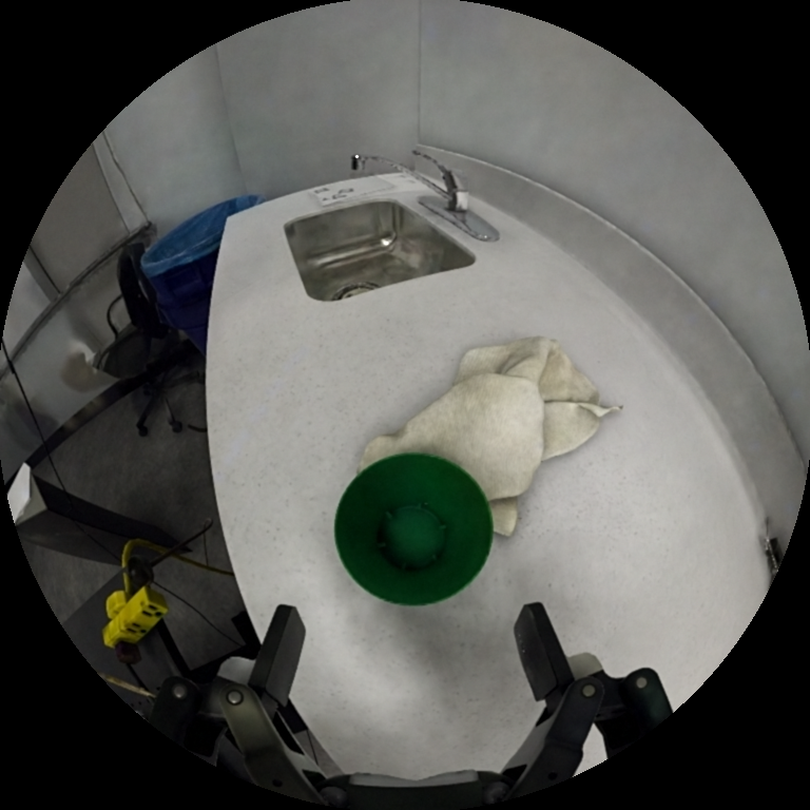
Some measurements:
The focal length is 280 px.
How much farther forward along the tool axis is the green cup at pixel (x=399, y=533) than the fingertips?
Something like 9.0 cm.

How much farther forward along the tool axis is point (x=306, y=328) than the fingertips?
Something like 24.3 cm.

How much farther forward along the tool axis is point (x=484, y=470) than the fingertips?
Something like 9.9 cm.

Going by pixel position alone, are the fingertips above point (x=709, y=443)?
No.

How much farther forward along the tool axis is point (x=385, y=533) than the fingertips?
Something like 9.0 cm.

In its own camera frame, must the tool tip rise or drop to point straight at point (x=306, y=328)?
I'd say up.

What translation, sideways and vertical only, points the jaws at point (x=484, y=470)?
Go 5.4 cm to the right and 1.0 cm up.

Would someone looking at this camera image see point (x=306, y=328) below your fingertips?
No.

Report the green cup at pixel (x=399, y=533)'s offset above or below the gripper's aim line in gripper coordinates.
The up/down offset of the green cup at pixel (x=399, y=533) from the tool axis, in the gripper's own frame, is 3.6 cm down.

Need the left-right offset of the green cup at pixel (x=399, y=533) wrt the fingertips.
Looks like 0.7 cm to the left.

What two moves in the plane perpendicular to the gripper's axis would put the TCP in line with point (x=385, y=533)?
The sideways and vertical offset from the gripper's axis to point (x=385, y=533) is 1.7 cm to the left and 3.6 cm down.

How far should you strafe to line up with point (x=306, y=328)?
Maybe 11.7 cm to the left.

